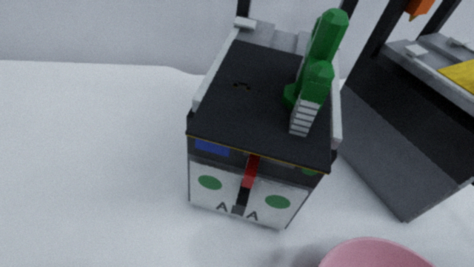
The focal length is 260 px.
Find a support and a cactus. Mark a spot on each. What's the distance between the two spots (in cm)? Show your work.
Support: pixel (301, 107), depth ≈ 16.2 cm
Cactus: pixel (324, 36), depth ≈ 15.4 cm
Difference in the image plane ≈ 4.3 cm
Depth difference = 16.2 − 15.4 = 0.8 cm
Total distance = √(difference in the image plane² + depth difference²) = √(4.3² + 0.8²) = 4.4 cm
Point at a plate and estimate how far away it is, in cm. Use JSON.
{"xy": [235, 125], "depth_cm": 17.6}
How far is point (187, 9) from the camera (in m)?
0.424
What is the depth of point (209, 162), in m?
0.248
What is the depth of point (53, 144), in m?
0.349
